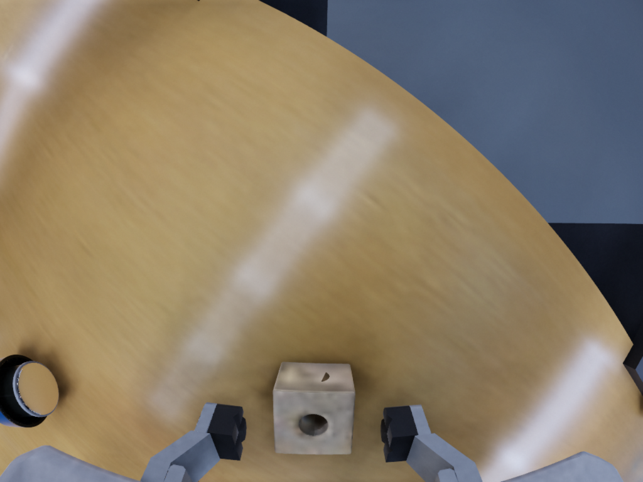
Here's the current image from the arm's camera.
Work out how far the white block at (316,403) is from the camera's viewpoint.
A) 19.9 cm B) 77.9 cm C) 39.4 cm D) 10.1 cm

D)

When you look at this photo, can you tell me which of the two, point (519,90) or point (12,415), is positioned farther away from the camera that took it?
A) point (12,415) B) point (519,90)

B)

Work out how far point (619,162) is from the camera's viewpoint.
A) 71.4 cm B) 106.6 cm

B)

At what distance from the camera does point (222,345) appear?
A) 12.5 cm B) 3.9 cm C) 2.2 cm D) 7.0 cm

A)

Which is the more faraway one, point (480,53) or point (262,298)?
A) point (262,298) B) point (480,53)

B)

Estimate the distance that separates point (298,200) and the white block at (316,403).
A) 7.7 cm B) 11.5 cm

A)

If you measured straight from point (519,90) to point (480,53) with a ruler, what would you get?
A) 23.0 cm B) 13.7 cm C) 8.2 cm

A)

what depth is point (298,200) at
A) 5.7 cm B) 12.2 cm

B)

